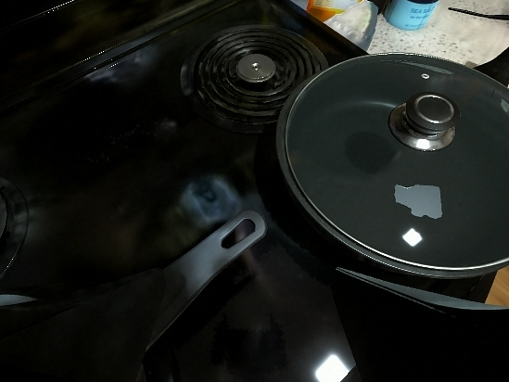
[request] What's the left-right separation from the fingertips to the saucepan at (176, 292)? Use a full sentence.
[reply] To be in line with the saucepan at (176, 292), the fingertips should slide 0.052 m to the left.
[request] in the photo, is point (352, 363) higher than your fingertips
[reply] No.
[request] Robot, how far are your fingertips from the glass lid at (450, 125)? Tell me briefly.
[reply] Distance from the fingertips to the glass lid: 0.234 m.
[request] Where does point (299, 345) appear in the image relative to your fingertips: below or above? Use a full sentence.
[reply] Point (299, 345) appears below the fingertips in the image.
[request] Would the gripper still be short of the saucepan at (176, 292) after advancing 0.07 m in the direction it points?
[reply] No
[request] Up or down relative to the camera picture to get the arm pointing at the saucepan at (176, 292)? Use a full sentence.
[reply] For the fingers to point right at the saucepan at (176, 292), the wrist-cam view says move down.
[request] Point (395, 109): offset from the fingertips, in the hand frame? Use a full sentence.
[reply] The gripper-frame move from the fingertips to point (395, 109) is 0.151 m to the right, 0.007 m up and 0.198 m forward.
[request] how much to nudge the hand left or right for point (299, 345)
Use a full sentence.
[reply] In the left-right direction, point (299, 345) is displaced from the claw by 0.052 m to the right.
